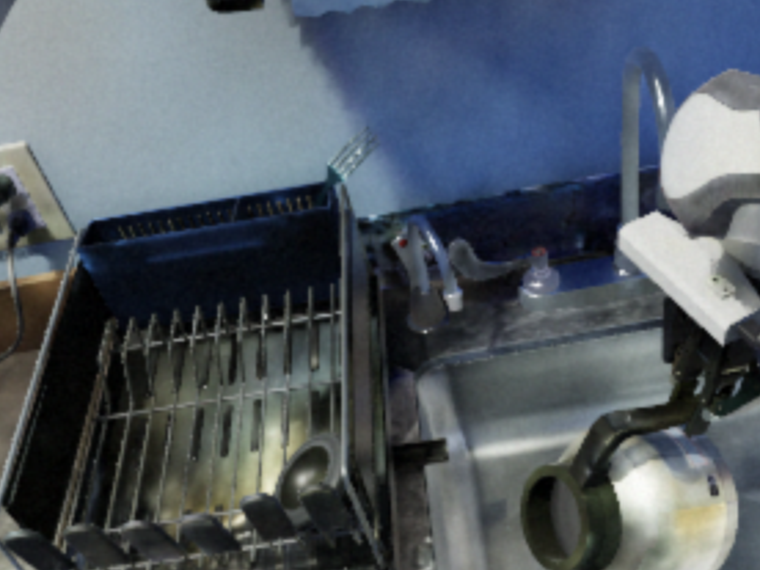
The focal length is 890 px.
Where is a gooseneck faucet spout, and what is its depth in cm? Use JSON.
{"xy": [637, 56], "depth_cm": 76.5}
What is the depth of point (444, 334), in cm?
99.8
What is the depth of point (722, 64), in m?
0.916
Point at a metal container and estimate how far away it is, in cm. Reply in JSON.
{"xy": [676, 524], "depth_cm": 78.7}
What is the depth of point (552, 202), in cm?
99.9
